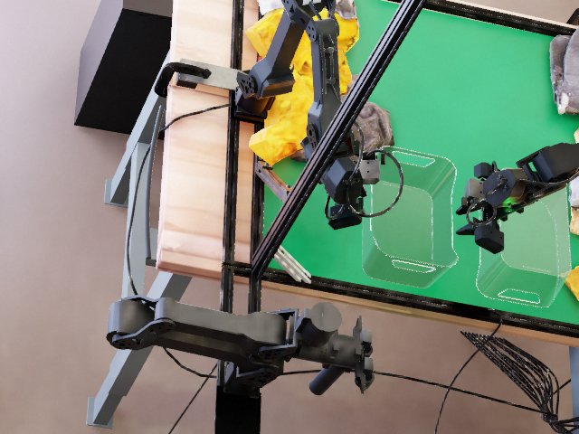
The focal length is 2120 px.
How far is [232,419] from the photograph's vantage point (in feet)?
12.406

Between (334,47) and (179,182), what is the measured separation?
0.441 meters

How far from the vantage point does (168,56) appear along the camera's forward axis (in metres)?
4.567

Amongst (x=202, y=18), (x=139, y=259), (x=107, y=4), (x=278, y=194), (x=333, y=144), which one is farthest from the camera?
(x=107, y=4)

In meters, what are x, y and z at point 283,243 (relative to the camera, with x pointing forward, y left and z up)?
(4.039, 0.011, -0.051)

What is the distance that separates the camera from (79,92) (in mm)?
5070

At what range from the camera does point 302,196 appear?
12.290ft

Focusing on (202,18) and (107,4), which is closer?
(202,18)

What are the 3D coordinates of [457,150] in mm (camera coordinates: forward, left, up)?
(4290, -340, 135)

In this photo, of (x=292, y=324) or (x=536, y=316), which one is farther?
(x=536, y=316)

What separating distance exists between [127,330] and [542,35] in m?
1.354

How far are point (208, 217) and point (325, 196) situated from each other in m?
0.251

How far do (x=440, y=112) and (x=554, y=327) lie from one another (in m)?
0.521

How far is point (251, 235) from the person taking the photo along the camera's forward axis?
4.022m

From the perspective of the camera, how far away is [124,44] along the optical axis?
478.3 centimetres

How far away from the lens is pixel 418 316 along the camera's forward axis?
4091mm

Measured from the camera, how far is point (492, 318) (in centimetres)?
408.6
